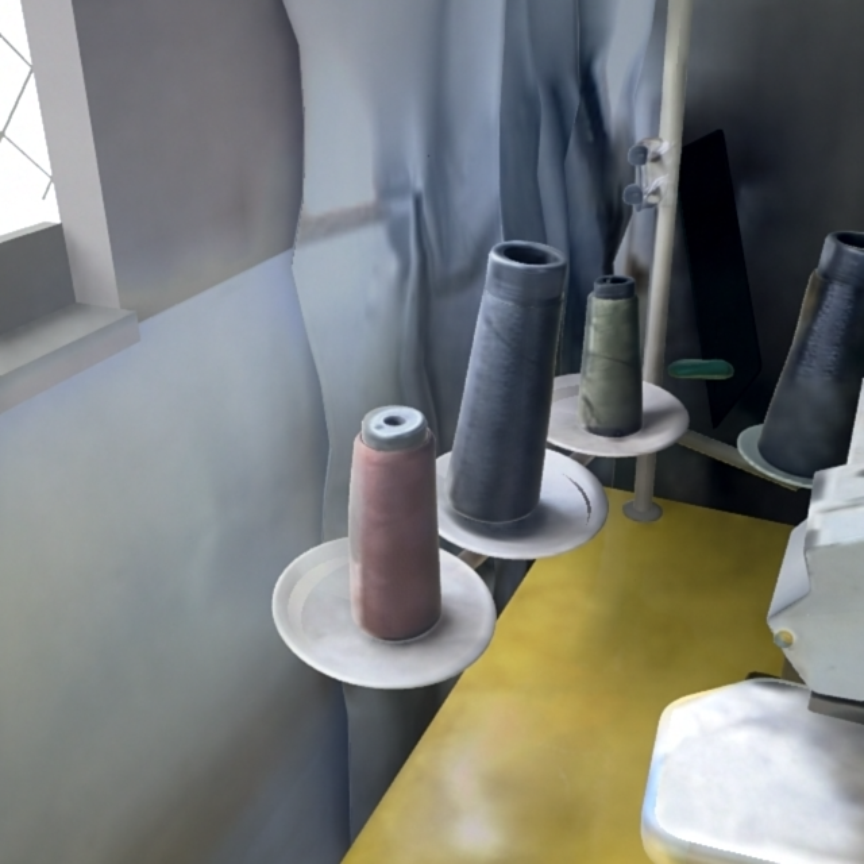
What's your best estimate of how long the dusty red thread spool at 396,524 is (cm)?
12.9 centimetres
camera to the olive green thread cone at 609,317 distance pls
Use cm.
65.6 centimetres
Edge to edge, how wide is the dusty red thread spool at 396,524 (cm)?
4.7 centimetres
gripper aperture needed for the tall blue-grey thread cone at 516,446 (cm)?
5.2 centimetres
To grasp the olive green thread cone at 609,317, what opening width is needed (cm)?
4.2 centimetres
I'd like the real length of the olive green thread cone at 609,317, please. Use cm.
11.6 centimetres
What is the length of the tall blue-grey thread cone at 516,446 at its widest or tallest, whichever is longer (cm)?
17.4 centimetres
